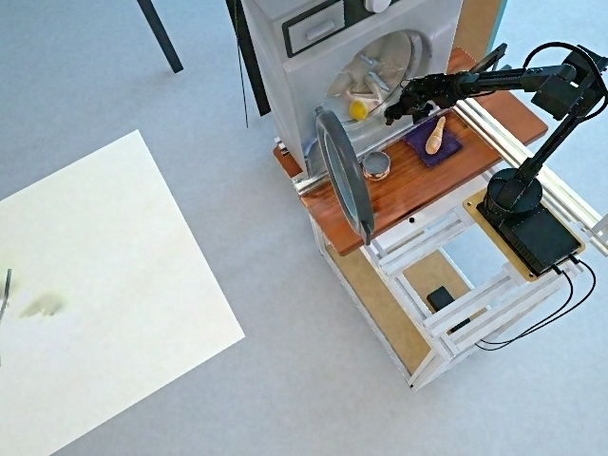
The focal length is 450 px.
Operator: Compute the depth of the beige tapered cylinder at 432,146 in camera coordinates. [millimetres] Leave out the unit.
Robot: 1057
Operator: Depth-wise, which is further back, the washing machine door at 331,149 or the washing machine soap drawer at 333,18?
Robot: washing machine door
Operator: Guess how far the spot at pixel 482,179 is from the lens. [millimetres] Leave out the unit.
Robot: 1083
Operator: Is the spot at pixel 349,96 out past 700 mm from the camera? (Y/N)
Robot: Y.
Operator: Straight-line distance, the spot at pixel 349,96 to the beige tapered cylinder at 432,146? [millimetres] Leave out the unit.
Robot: 233
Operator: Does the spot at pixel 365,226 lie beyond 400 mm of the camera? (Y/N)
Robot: Y.
